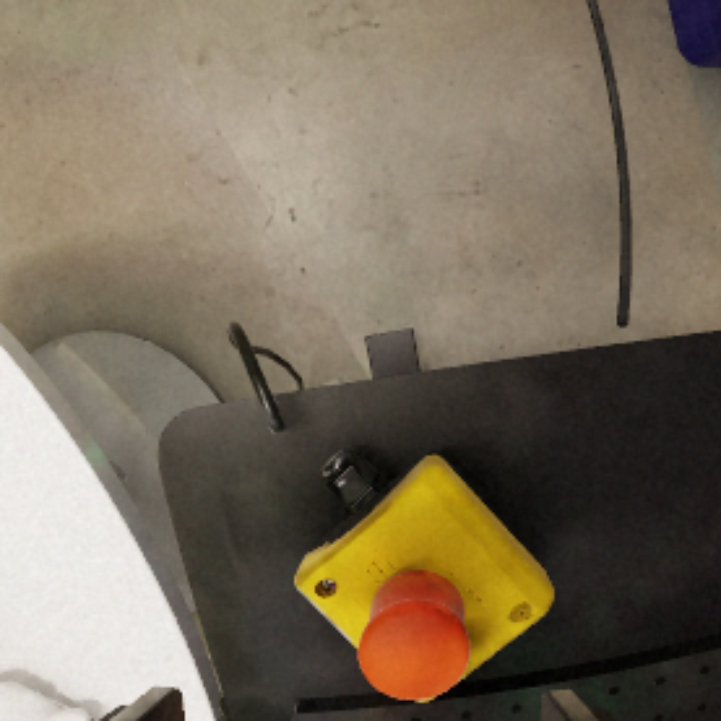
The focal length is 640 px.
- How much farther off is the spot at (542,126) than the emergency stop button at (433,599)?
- 31.5 inches farther.
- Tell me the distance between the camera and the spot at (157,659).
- The spot at (157,659) sits about 15.3 inches away.
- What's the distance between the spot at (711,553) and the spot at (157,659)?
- Approximately 13.9 inches.
